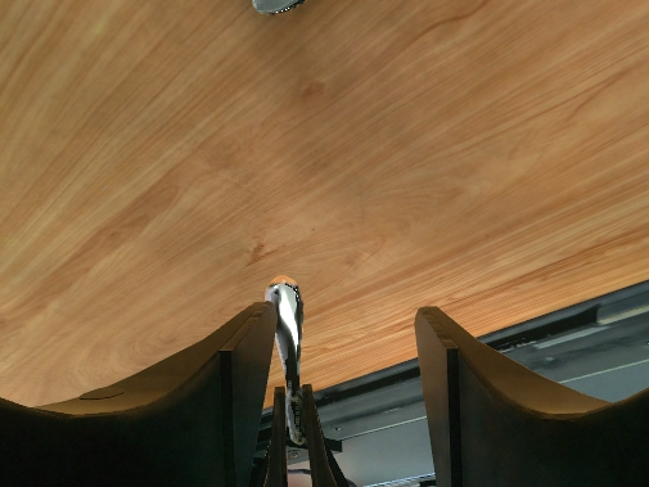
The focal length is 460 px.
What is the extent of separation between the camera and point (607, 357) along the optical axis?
401mm

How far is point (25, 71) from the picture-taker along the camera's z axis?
0.16 meters

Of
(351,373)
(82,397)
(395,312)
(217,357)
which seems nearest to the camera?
(82,397)

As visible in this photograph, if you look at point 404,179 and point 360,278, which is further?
point 360,278

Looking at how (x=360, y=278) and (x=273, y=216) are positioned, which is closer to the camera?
(x=273, y=216)

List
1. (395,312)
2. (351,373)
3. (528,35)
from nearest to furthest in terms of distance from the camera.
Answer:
1. (528,35)
2. (395,312)
3. (351,373)

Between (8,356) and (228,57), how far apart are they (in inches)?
12.81

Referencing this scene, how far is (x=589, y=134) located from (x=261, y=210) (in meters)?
0.15

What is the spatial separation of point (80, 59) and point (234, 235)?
0.11m

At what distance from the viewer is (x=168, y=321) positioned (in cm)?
32.2

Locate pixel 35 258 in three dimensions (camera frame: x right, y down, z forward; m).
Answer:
(-0.156, 0.008, 0.255)

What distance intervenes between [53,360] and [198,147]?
0.896 ft

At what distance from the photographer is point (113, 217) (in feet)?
0.75

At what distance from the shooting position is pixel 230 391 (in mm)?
104

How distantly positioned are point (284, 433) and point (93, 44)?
179mm

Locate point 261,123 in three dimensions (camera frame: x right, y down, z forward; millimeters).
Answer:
(-25, -48, 183)

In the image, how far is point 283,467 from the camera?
209mm

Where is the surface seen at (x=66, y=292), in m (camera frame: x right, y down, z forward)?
(-0.157, 0.030, 0.285)

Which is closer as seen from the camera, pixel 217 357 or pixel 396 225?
pixel 217 357

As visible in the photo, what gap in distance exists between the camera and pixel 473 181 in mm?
215

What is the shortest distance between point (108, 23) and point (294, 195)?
0.331ft

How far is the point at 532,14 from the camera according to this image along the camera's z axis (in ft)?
0.49

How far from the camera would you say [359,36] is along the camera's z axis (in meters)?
0.15
